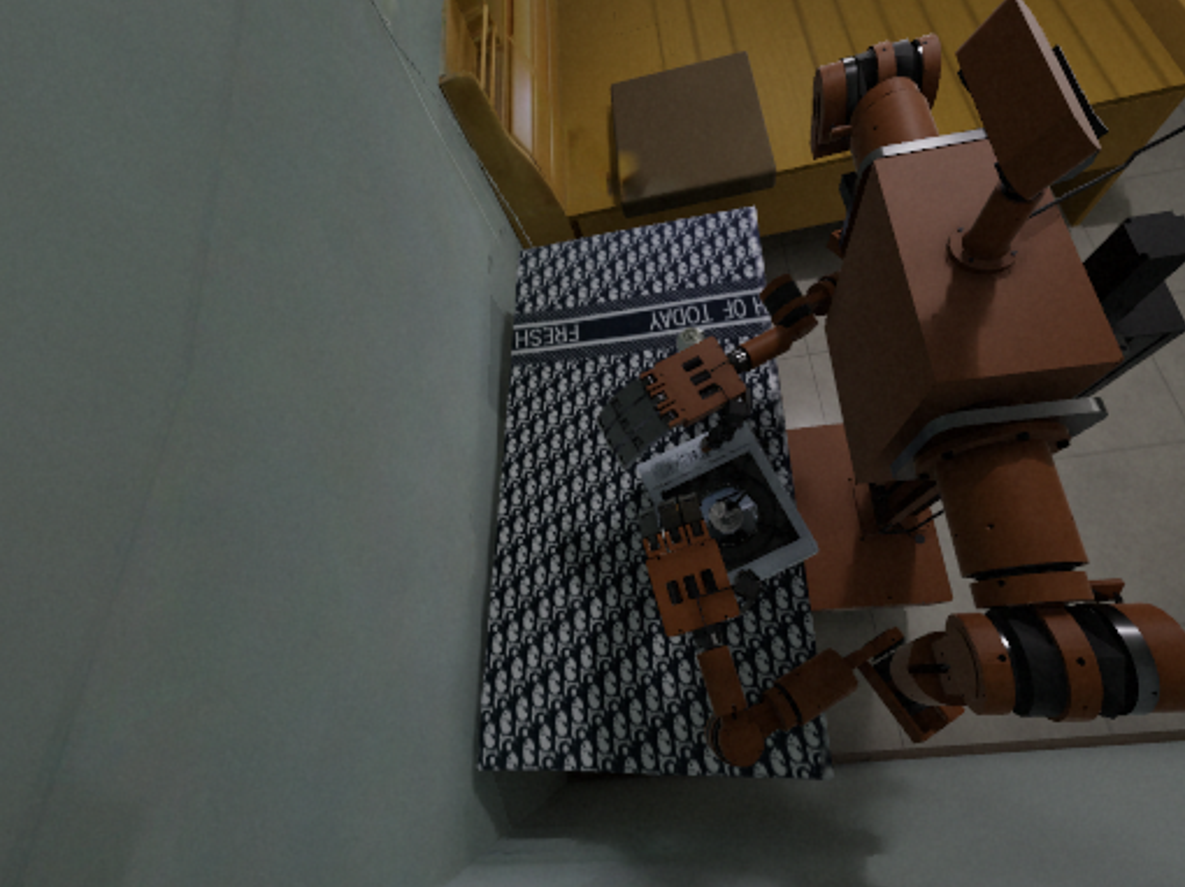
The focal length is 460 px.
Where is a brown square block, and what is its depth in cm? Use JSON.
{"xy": [665, 166], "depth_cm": 157.6}
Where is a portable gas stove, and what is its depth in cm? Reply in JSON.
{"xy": [656, 472], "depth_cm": 99.7}
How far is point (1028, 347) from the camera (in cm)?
43.3
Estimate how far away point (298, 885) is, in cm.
58.1
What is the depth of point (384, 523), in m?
0.824
